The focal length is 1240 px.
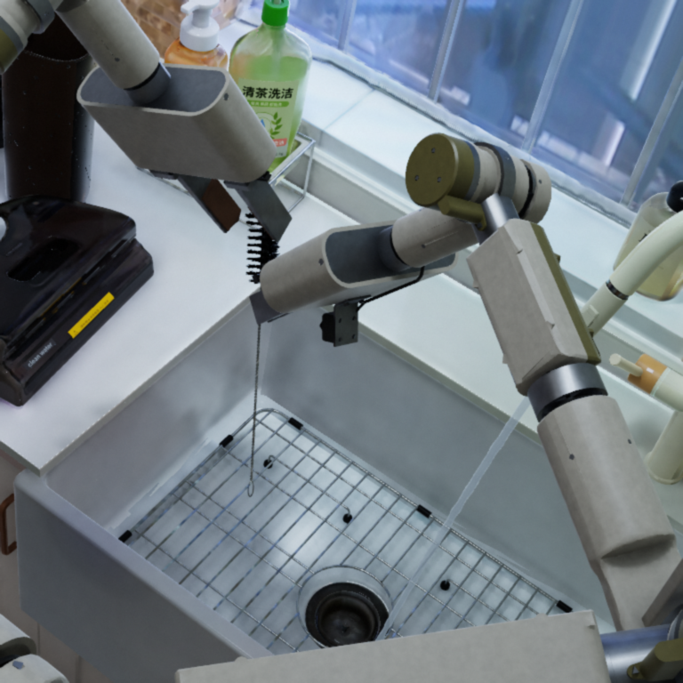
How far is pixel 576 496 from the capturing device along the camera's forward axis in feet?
2.42

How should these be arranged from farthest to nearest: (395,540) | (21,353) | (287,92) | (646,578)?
(395,540)
(287,92)
(21,353)
(646,578)

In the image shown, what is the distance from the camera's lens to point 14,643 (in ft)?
2.26

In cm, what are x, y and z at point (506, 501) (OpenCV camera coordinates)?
(21.2, 20.5, 159.3)

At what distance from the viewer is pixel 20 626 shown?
1.67m

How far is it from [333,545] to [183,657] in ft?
1.14

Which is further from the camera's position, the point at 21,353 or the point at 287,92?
the point at 287,92

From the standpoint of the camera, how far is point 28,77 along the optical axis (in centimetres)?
144.9

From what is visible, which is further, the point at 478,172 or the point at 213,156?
the point at 213,156

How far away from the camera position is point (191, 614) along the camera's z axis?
1269 mm

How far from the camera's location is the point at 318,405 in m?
1.72

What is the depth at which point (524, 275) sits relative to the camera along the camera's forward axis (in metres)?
0.80

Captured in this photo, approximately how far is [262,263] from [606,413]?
434 millimetres

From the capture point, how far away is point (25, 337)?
1388mm

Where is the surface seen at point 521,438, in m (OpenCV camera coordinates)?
(0.220, 0.119, 1.513)

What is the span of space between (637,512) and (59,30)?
1.08m

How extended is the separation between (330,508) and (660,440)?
45.8cm
